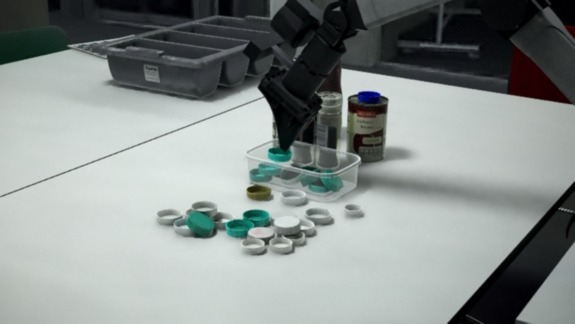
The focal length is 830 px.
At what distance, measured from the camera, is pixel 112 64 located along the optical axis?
78.19 inches

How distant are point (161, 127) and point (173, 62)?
0.211 meters

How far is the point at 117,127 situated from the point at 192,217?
1.824ft

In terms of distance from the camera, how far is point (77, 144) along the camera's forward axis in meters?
1.601

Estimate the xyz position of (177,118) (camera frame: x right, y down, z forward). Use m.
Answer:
(-0.233, -0.093, 1.777)

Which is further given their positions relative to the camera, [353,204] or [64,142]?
[64,142]

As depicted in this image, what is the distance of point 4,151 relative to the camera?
1556mm

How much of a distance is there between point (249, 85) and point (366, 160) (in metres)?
0.600

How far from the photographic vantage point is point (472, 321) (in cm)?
210.9

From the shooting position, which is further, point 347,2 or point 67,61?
point 67,61

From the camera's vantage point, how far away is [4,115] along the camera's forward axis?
1.779 m

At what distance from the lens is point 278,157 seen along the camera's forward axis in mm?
1380

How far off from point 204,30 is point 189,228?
1129 millimetres

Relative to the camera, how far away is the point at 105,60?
228.5 centimetres

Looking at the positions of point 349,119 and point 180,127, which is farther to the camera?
point 180,127

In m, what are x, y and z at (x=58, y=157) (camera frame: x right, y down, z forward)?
(-0.418, -0.008, 1.525)

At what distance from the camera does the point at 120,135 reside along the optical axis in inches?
65.27
